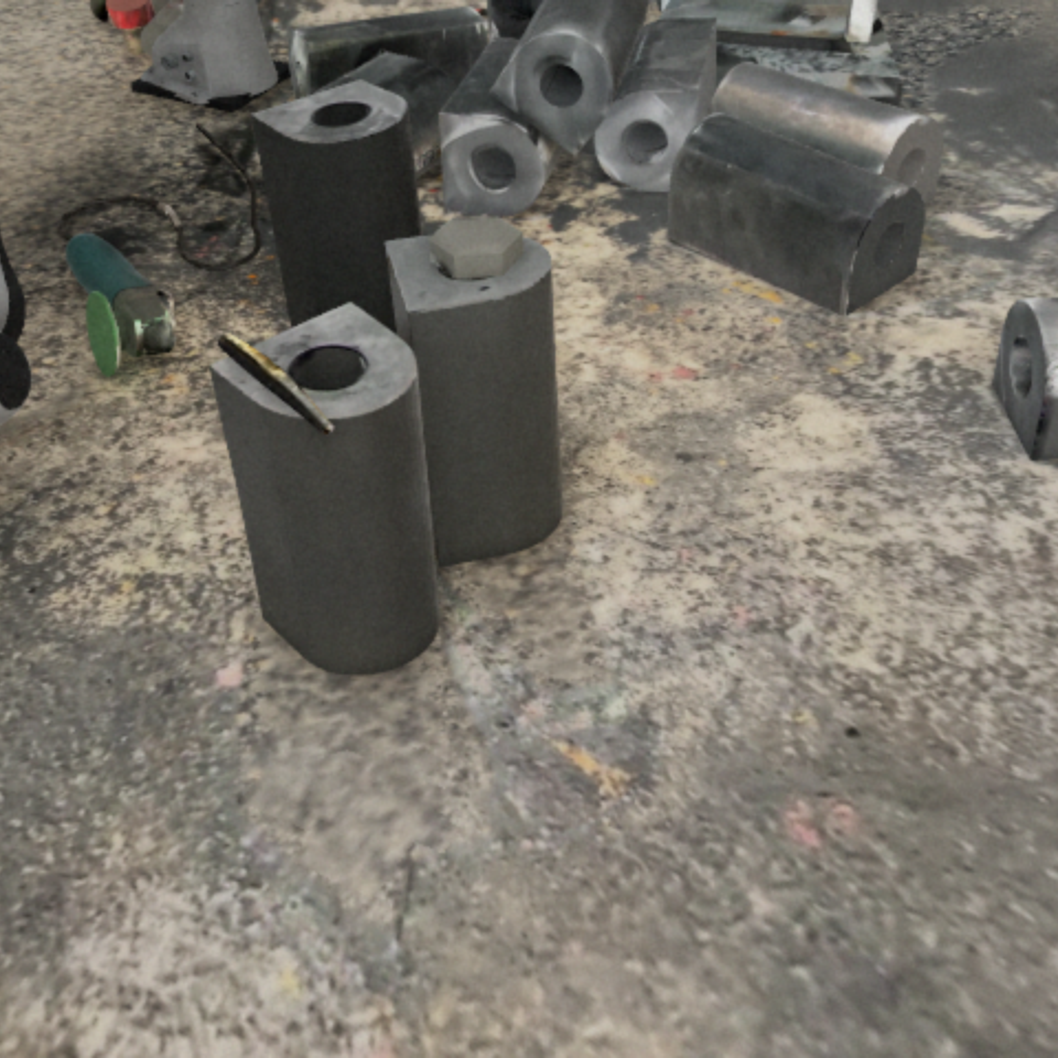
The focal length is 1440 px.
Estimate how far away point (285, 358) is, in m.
1.182
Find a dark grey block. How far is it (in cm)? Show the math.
Location: (336, 494)
Opposite edges: (303, 321), (379, 673)
Apparent size = √((379 − 303)² + (673 − 321)²) = 360 px
True size ≈ 32.0 cm
Depth = focal length × true size / apparent size = 1440 × 32.0 / 360 = 128.0 cm
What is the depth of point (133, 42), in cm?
243.5
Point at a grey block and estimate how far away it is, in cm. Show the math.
Location: (558, 102)
Opposite edges: (527, 30), (619, 83)
Apparent size = √((619 − 527)² + (83 − 30)²) = 106 px
True size ≈ 14.5 cm
Depth = focal length × true size / apparent size = 1440 × 14.5 / 106 = 197.0 cm
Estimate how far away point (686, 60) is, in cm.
201.9
